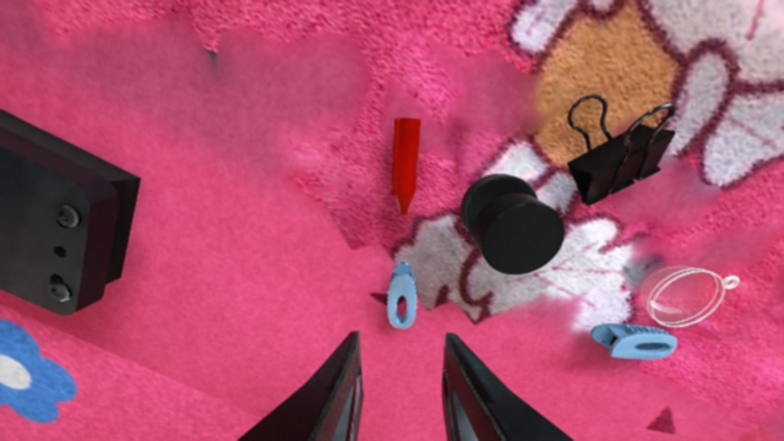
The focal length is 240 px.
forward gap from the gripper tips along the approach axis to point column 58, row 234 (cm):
1.7
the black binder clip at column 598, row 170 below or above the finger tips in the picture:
above
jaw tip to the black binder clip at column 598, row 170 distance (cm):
9.9
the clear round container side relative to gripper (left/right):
right
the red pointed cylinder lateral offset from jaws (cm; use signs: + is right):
+0.3
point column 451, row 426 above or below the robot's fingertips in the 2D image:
below
